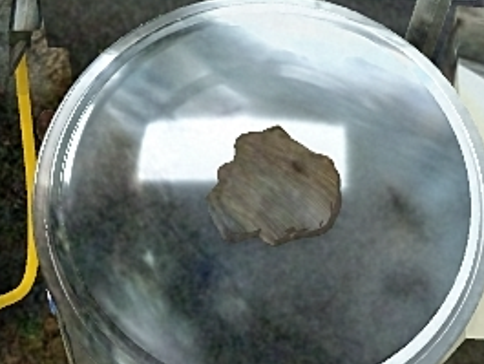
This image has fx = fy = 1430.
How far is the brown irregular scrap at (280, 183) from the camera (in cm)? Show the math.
Actual size ≈ 16.3 cm
Edges: (206, 202), (337, 170)
Apparent size = √((337 - 206)² + (202 - 170)²) = 135 px
Distance = focal length × actual size / apparent size = 1430 × 16.3 / 135 = 172.7 cm
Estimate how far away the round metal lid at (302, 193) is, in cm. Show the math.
Actual size ≈ 51.7 cm
Edges: (64, 273), (465, 139)
Apparent size = √((465 - 64)² + (273 - 139)²) = 423 px
Distance = focal length × actual size / apparent size = 1430 × 51.7 / 423 = 174.8 cm
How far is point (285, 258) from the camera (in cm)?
167.4
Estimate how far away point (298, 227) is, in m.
1.679
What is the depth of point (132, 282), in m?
1.664
